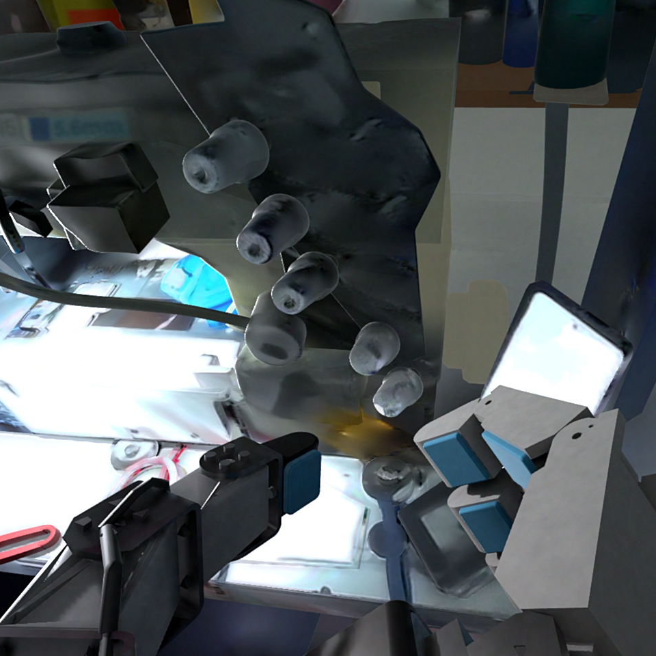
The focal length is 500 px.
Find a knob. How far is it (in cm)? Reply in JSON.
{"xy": [257, 238], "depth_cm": 21.7}
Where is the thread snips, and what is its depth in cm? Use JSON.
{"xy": [20, 536], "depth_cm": 39.8}
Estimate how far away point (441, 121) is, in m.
0.240
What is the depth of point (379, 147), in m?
0.229
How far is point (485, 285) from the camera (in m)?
0.415
